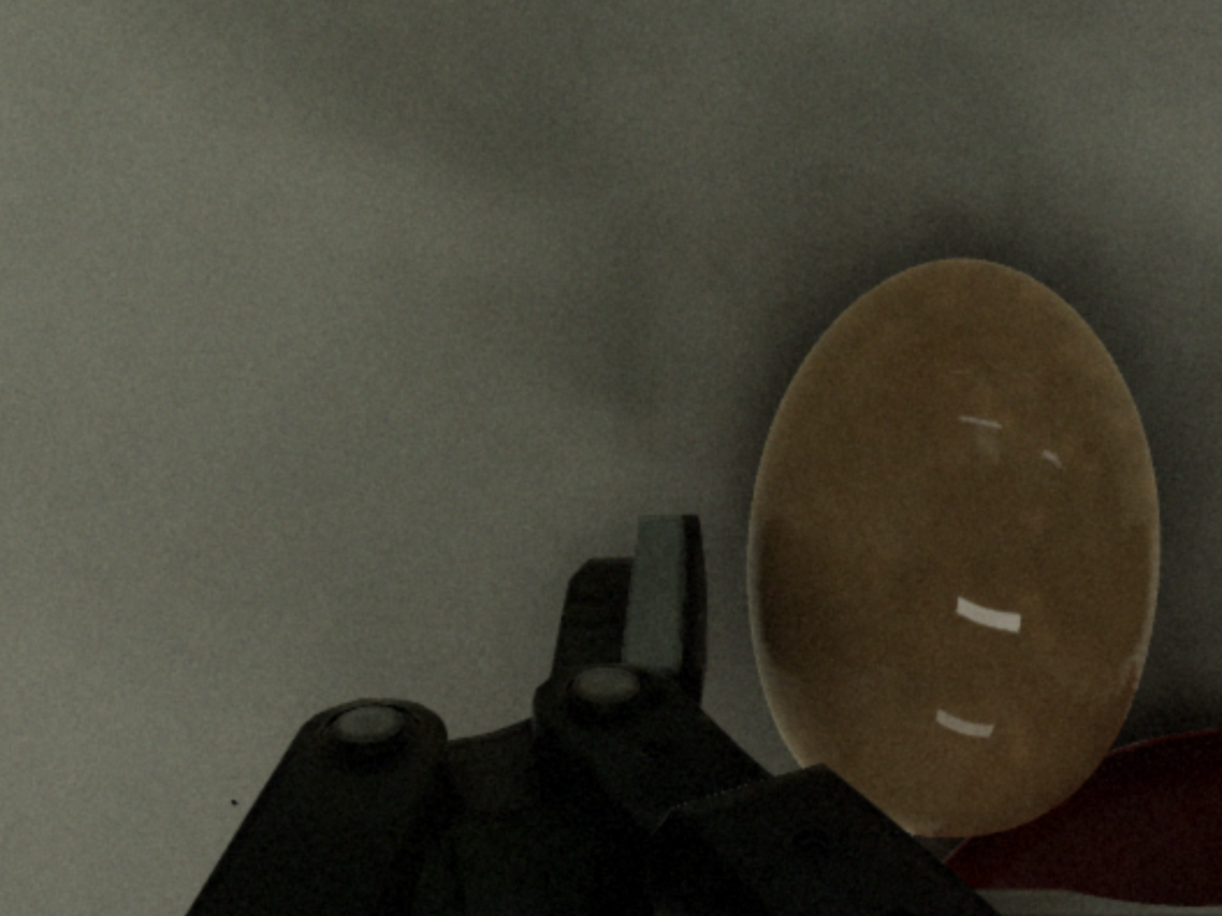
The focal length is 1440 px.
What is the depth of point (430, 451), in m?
0.18
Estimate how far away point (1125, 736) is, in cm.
19.6
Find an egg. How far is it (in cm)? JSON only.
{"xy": [1019, 601], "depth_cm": 13.8}
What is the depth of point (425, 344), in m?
0.17
